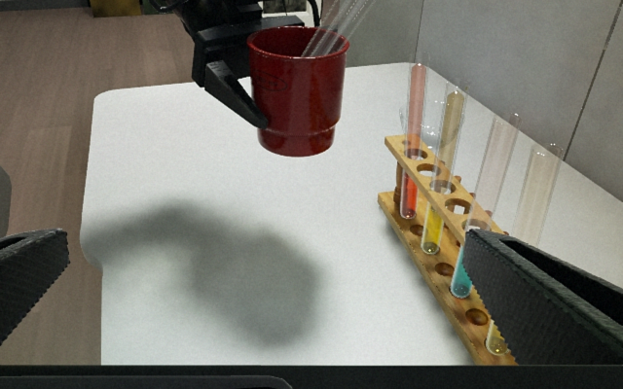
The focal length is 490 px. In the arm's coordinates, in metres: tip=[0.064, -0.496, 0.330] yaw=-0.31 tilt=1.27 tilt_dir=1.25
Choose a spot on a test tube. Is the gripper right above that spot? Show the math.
Test tube: at (532, 213)
Going straight down, the gripper lands: below the picture
Offset right in the picture ~ 0.149 m
Offset up in the picture ~ 0.151 m
Picture right, in the arm's axes = (cos(yaw), sin(yaw)) = (cos(-0.31), sin(-0.31)) = (0.952, -0.305)
Picture up, in the arm's axes = (-sin(yaw), cos(yaw)) = (0.305, 0.952)
Move = offset right * picture right + offset up * picture up = 0.149 * (0.952, -0.305) + 0.151 * (0.305, 0.952) = (0.188, 0.098) m
Target = tip + move = (0.064, -0.496) + (0.188, 0.098) = (0.252, -0.398) m
Length of the move = sqrt(0.188**2 + 0.098**2) = 0.212 m
Lined up (within 0.02 m)? 0.212 >= 0.02, so no
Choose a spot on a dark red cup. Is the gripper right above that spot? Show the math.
Dark red cup: at (297, 103)
Going straight down, the gripper lands: below the picture
Offset right in the picture ~ 0.002 m
Offset up in the picture ~ 0.260 m
Picture right, in the arm's axes = (cos(yaw), sin(yaw)) = (cos(-0.31), sin(-0.31)) = (0.952, -0.305)
Picture up, in the arm's axes = (-sin(yaw), cos(yaw)) = (0.305, 0.952)
Move = offset right * picture right + offset up * picture up = 0.002 * (0.952, -0.305) + 0.260 * (0.305, 0.952) = (0.081, 0.247) m
Target = tip + move = (0.064, -0.496) + (0.081, 0.247) = (0.145, -0.249) m
Length of the move = sqrt(0.081**2 + 0.247**2) = 0.260 m
Lined up (within 0.02 m)? 0.260 >= 0.02, so no
